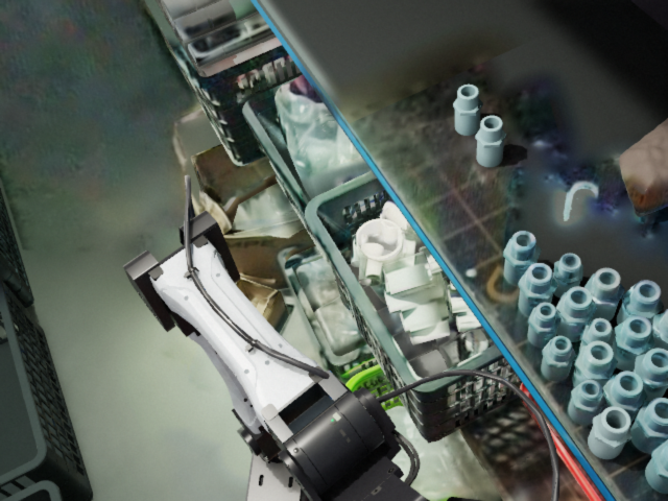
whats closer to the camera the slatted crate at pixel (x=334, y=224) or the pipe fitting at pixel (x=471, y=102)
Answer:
pipe fitting
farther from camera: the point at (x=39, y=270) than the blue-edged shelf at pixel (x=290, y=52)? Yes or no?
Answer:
yes
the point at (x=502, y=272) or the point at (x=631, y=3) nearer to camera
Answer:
point at (x=502, y=272)
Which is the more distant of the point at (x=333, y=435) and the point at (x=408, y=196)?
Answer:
point at (x=408, y=196)
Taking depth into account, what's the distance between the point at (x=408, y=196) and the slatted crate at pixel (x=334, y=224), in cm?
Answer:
29.1
